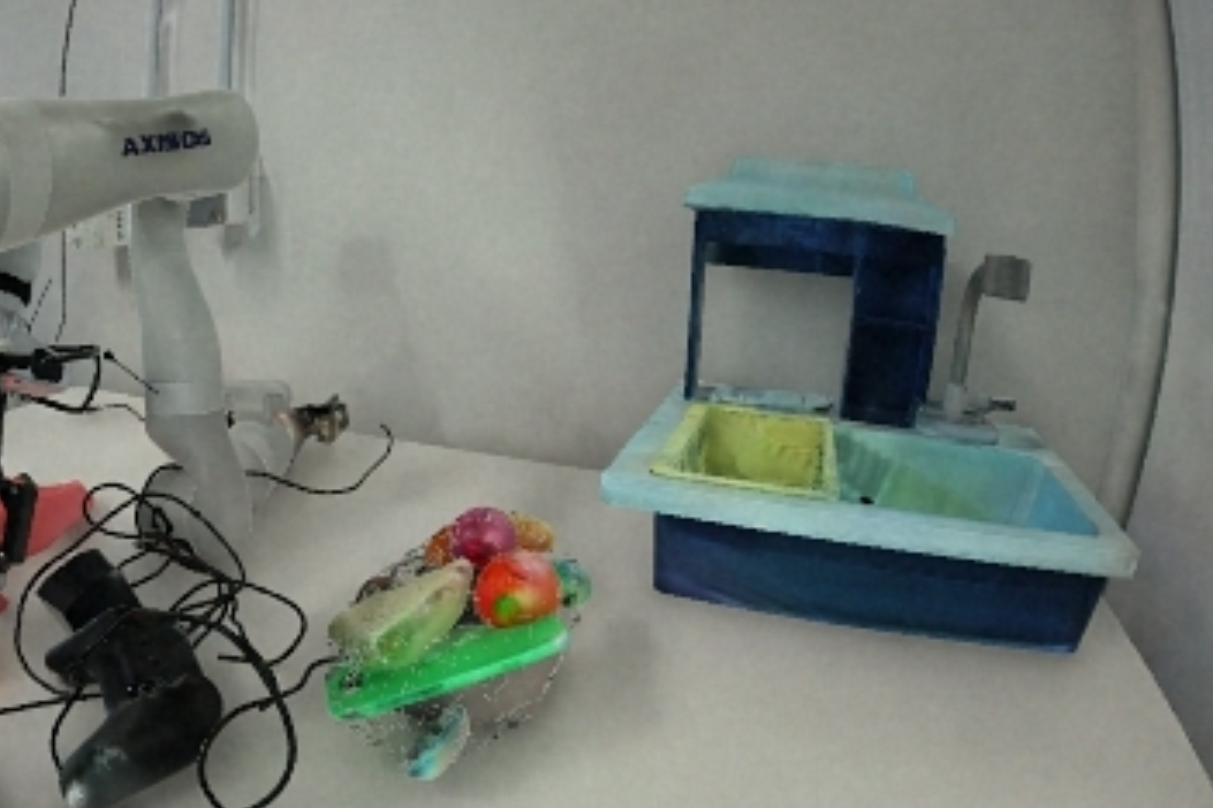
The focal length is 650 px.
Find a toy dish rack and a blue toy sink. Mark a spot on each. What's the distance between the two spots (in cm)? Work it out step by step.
Toy dish rack: pixel (730, 447), depth ≈ 58.3 cm
Blue toy sink: pixel (1014, 543), depth ≈ 34.1 cm
Offset in the image plane ≈ 14.5 cm
Depth offset = 58.3 - 34.1 = 24.2 cm
Distance = √(offset in the image plane² + depth offset²) = √(14.5² + 24.2²) = 28.2 cm
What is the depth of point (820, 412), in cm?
56.3
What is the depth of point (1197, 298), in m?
0.370
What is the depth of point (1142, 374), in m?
0.482
